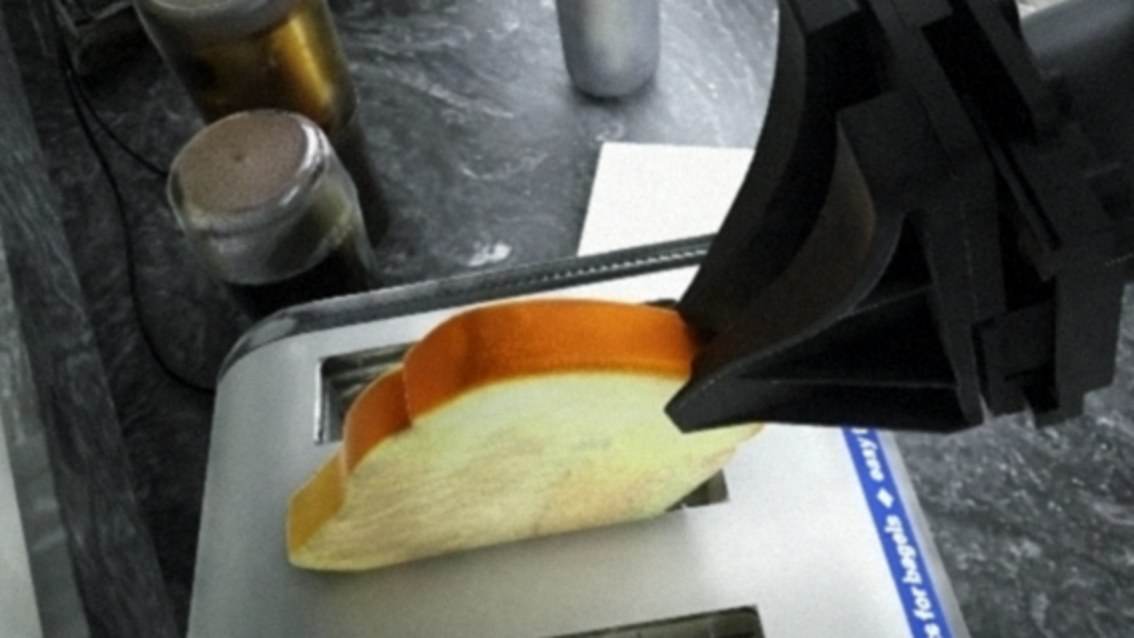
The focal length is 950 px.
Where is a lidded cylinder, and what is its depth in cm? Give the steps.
Location: (241, 173)
Opposite edges: (187, 240), (355, 187)
Apparent size = sqrt((355 - 187)^2 + (240 - 187)^2) = 176 px
True size: about 8.1 cm
Distance = focal length * true size / apparent size = 950 * 8.1 / 176 = 43.7 cm
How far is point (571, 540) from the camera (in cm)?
29.4
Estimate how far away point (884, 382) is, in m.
0.209
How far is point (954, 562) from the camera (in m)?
0.461
